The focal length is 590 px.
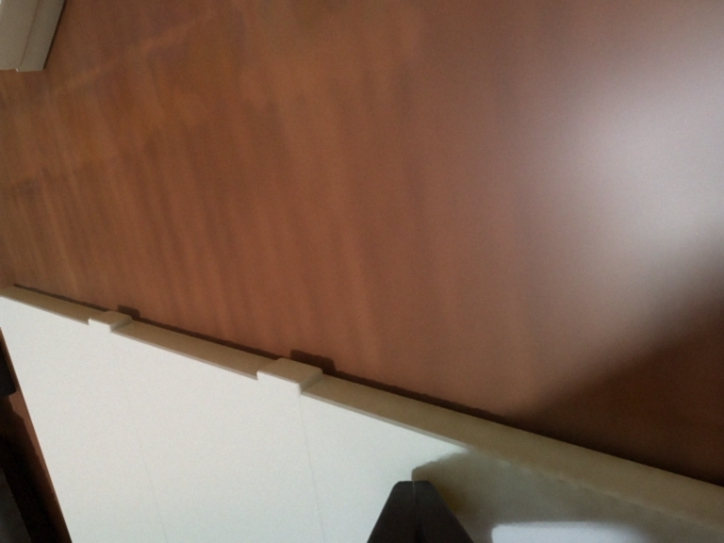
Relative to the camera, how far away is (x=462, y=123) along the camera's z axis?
92 mm

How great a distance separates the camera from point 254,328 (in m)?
0.147

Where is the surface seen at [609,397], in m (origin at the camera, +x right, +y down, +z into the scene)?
(0.038, 0.019, 0.090)

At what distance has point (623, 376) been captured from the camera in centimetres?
8.8

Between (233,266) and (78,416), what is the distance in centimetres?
12.2

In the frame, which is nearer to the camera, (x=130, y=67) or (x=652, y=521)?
(x=652, y=521)

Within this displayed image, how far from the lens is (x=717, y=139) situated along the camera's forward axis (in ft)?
0.233

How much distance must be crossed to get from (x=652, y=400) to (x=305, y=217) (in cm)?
7.1

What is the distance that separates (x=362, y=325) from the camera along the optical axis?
121mm

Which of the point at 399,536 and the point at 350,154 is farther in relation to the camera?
the point at 350,154

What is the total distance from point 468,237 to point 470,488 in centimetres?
4.3

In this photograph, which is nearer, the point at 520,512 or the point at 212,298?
the point at 520,512

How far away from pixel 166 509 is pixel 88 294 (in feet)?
0.256

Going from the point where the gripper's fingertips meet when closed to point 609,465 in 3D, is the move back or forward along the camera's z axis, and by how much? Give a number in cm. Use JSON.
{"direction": "back", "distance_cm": 2.0}

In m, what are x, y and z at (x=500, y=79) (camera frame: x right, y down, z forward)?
(0.020, -0.028, 0.086)

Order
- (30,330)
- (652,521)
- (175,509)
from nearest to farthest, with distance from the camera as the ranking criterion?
(652,521)
(175,509)
(30,330)

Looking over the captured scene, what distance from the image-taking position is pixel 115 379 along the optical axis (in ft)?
0.617

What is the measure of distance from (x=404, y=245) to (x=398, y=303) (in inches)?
0.47

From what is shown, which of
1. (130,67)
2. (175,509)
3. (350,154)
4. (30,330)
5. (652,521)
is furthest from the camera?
(30,330)

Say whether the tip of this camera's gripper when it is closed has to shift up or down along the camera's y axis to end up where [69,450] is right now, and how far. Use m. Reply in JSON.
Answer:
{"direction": "down", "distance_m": 0.029}

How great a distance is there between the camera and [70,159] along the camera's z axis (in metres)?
0.185

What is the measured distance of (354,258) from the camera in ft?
0.383

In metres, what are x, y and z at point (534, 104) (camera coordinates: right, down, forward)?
(0.024, -0.024, 0.084)

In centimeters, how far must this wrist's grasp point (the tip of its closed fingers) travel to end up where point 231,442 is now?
5.9

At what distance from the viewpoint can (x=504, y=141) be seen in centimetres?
8.9

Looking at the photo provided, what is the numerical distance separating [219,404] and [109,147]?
3.09 inches

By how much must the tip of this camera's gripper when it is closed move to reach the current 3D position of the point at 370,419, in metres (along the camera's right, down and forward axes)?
(-0.008, -0.016, 0.003)
